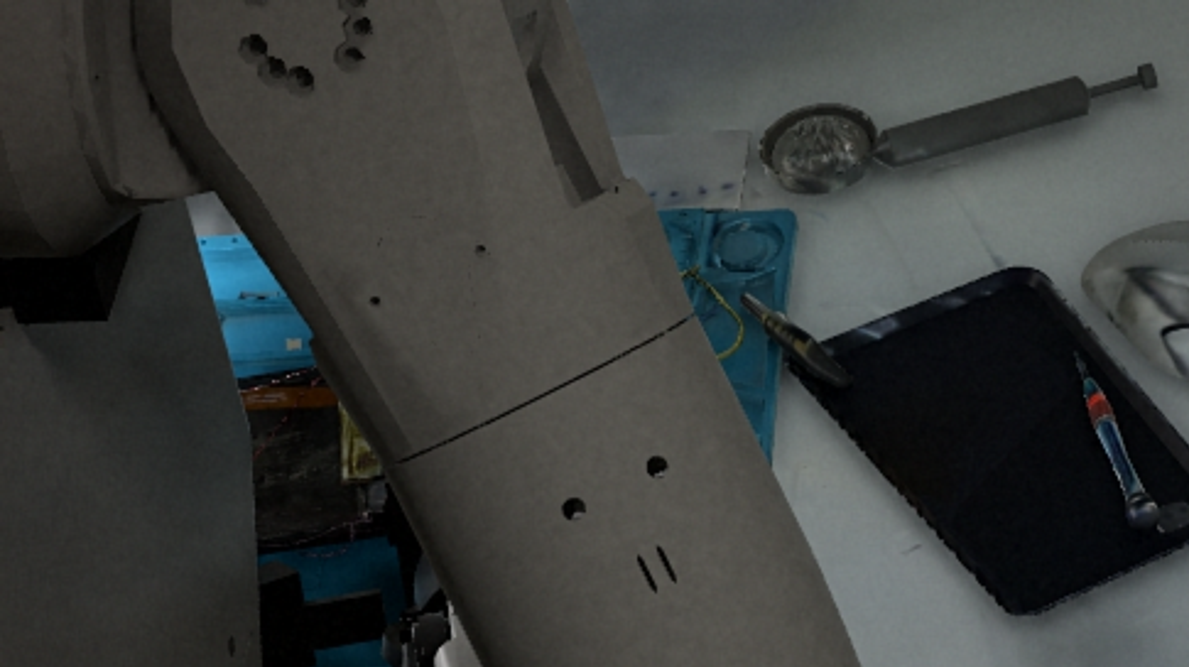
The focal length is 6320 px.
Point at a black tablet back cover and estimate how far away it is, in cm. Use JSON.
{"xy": [986, 351], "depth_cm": 277.7}
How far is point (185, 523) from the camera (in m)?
2.275
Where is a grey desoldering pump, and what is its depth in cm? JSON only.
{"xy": [986, 131], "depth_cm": 287.5}
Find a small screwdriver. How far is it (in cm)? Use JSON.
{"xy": [1101, 420], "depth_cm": 271.9}
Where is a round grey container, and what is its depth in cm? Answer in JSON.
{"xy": [849, 175], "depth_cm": 287.3}
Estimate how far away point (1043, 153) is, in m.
2.878
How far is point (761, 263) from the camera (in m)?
2.843
